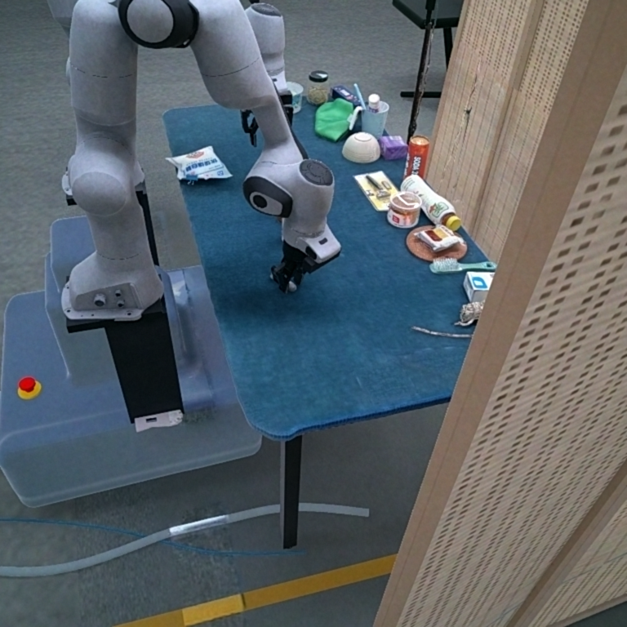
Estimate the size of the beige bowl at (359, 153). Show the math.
Physical span: about 11.2 cm
Edge pixels: (345, 143), (380, 152)
Apparent span = sqrt((380 - 345)^2 + (152 - 143)^2) = 36 px
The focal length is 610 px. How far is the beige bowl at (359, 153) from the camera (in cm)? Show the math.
Distance = focal length * physical span / apparent span = 610 * 11.2 / 36 = 189.8 cm
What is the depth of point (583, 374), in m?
0.655
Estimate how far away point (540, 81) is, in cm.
214.5
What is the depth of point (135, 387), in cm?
152.3
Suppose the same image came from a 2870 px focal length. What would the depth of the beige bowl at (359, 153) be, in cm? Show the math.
Distance = focal length * physical span / apparent span = 2870 * 11.2 / 36 = 892.9 cm
